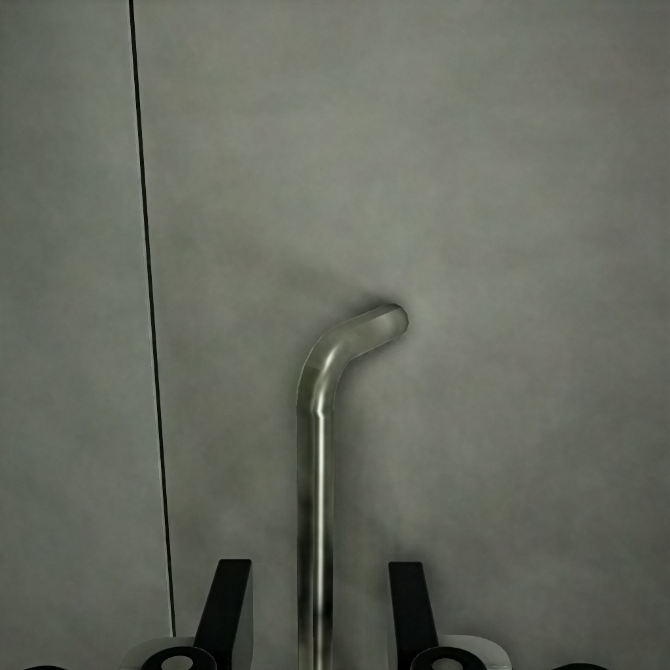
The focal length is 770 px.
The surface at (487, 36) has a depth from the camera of 13.1 centimeters.
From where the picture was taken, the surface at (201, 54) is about 16.8 centimeters away.
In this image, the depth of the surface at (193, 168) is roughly 17.8 centimeters.
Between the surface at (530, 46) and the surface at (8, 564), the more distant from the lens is the surface at (8, 564).
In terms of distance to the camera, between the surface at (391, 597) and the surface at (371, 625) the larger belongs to the surface at (371, 625).
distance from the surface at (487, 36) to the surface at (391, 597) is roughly 10.3 centimeters
